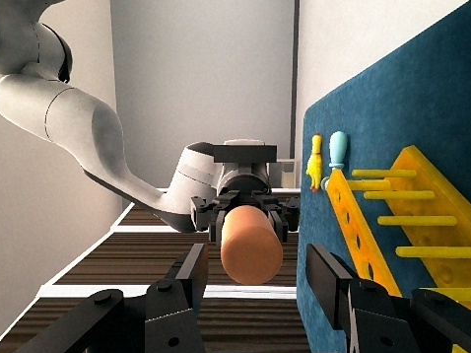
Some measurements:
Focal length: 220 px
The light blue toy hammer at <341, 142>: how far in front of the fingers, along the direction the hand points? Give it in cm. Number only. 31.1
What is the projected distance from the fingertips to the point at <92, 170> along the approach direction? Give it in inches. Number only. 10.8
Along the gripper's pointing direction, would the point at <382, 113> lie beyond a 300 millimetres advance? No
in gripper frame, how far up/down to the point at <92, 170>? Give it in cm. up 3.1
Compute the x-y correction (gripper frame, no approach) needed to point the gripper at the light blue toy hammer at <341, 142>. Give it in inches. right 7.2; up 3.2
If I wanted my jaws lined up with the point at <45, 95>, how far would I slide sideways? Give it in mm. left 325
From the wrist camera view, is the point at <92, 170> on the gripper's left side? Yes
